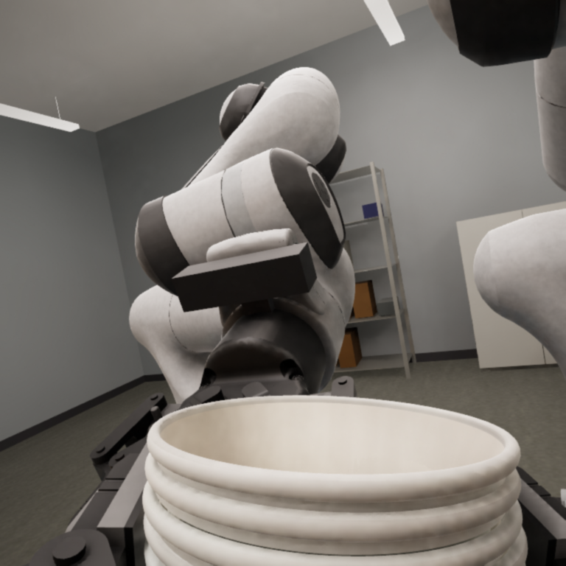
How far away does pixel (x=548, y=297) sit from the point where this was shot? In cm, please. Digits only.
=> 40.4
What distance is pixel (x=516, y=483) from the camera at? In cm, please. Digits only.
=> 7.3
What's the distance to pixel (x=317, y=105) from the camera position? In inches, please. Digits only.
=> 20.4
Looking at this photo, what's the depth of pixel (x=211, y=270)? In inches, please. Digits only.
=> 11.1
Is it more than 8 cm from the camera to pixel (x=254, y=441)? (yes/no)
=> yes
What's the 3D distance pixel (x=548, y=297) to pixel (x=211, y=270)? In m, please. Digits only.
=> 0.316
